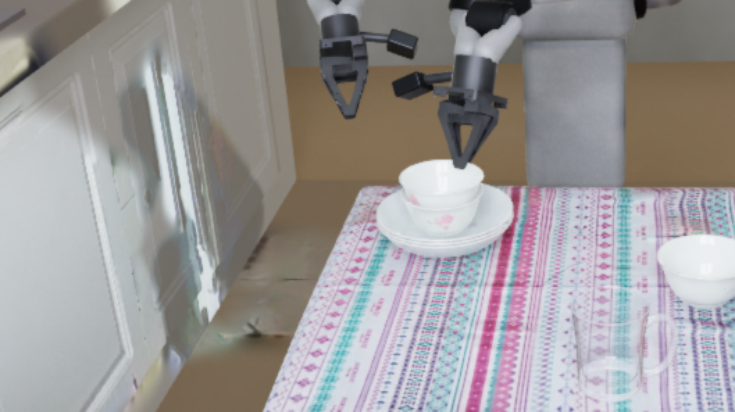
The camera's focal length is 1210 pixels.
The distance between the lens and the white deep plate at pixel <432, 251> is 5 ft.
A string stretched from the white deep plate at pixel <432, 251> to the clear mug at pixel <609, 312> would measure 1 ft.
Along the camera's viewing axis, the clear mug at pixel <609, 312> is 4 ft out.
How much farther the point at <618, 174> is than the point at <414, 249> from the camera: 2 ft.
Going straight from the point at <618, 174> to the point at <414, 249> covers 2 ft.
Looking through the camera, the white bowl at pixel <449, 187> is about 5 ft away.
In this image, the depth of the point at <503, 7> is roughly 5 ft.
